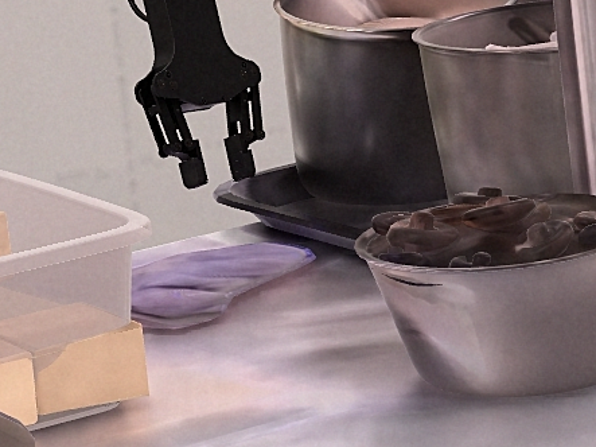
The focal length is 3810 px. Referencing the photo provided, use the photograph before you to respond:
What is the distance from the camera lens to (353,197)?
2.714 m

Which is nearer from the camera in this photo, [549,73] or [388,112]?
[549,73]

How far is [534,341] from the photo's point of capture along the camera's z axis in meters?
2.226

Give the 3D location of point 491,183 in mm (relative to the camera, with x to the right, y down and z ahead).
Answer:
(129, -26, 2543)

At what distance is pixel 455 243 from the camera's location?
88.91 inches

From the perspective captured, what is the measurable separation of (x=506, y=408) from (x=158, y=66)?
0.467 meters

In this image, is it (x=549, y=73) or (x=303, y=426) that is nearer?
(x=303, y=426)

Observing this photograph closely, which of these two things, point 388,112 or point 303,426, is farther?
point 388,112

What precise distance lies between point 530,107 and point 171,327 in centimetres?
28.0

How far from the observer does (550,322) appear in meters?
2.223

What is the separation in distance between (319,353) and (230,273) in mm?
195

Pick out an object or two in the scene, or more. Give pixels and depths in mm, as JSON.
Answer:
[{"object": "small steel pot", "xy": [553, 300], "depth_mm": 2219}, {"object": "purple cloth", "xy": [171, 283], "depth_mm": 2552}, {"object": "tofu block", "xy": [98, 376], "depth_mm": 2287}]

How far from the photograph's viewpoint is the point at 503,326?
2222 millimetres

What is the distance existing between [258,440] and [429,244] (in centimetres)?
15.6

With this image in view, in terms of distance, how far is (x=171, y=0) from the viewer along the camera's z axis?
2.581 meters

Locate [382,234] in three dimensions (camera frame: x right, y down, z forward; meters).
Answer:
(0.051, 0.007, 2.310)

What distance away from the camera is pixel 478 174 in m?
2.548

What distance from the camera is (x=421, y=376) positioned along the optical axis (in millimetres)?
2286
